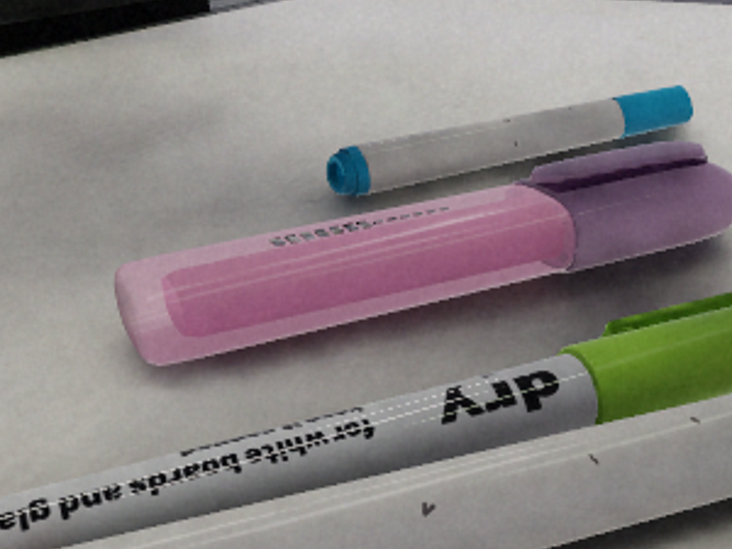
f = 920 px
Operator: I'd like the distance from the camera to the purple cap at [669, 184]. Use cm.
Robot: 17
Operator: What's the range from the camera to the spot at [672, 474]? Use cm.
Robot: 10
Operator: By what amount is the spot at [23, 159] deeper than the spot at [267, 506]? Use cm.
Robot: 17
Operator: Give me the range from the camera to the spot at [291, 198]. Use cm.
Robot: 22
Operator: Which is closest to the camera between the spot at [40, 206] and the spot at [181, 125]?
Robot: spot at [40, 206]
Operator: Report the depth value at the spot at [559, 408]. Use cm.
Robot: 11
